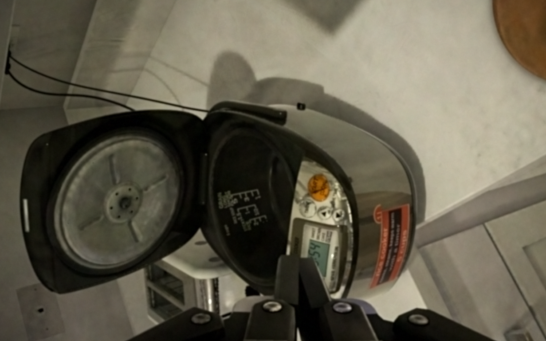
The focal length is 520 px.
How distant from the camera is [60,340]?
106.9 cm

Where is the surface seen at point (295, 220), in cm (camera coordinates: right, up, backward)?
(2.4, -5.4, -57.0)

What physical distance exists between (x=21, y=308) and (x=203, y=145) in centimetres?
59.8

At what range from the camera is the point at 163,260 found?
33.74 inches

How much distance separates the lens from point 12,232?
1.12 metres

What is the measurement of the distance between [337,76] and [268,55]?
6.52 inches

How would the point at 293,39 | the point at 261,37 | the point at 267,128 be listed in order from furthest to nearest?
the point at 261,37
the point at 293,39
the point at 267,128

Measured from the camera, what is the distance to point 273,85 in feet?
2.85

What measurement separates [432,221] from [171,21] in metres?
0.68

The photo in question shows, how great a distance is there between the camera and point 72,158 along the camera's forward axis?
23.59 inches

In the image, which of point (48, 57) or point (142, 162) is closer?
point (142, 162)

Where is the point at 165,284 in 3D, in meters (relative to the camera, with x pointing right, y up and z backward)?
(-0.186, -0.197, -0.900)

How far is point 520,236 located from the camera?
889 mm

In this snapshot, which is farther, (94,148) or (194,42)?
(194,42)

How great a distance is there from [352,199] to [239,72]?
0.46 meters

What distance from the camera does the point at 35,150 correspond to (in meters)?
0.58

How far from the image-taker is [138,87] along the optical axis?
130.4 cm

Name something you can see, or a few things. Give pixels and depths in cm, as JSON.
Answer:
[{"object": "black cable", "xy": [7, 67], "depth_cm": 104.2}, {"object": "rice cooker", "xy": [144, 182], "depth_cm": 69.1}]
